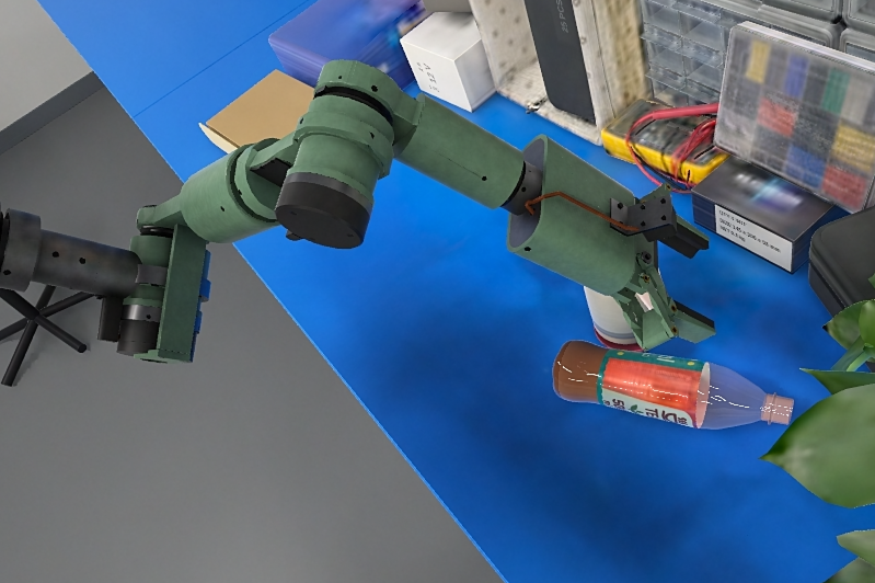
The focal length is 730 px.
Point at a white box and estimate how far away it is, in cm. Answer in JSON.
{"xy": [462, 59], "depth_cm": 106.8}
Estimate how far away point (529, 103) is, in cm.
108.5
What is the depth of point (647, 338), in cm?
57.8
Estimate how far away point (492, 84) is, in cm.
112.6
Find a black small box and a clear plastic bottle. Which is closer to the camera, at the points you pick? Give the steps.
Black small box: pixel (770, 207), depth ≈ 78.1 cm
Clear plastic bottle: pixel (665, 375), depth ≈ 69.1 cm
Comparison: 69.1 < 78.1
Answer: clear plastic bottle
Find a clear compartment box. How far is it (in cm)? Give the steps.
Pixel: (827, 104)
Edge pixels: (781, 180), (826, 47)
Span in pixels = sqrt((826 - 781)^2 + (180 - 47)^2) = 140 px
Actual span ≈ 13.7 cm
Depth = focal length * actual span / span in pixels = 730 * 13.7 / 140 = 71.4 cm
